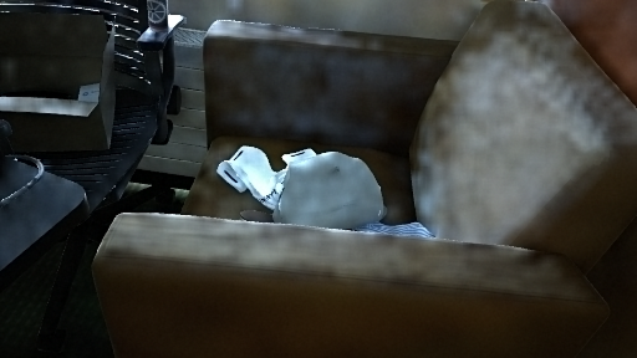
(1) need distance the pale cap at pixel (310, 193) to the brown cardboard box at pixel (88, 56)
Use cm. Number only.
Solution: 69.1
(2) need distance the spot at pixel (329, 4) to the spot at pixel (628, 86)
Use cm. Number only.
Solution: 73.8
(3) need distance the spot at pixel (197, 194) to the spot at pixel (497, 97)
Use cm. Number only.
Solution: 64.6
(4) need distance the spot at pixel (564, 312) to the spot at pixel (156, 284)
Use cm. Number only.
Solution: 51.7
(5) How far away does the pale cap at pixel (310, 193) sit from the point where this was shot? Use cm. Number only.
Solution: 89.7
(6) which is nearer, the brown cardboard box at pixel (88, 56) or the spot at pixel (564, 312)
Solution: spot at pixel (564, 312)
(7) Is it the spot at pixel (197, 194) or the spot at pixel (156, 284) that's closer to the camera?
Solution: spot at pixel (156, 284)
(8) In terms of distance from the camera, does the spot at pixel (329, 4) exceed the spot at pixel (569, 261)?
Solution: yes
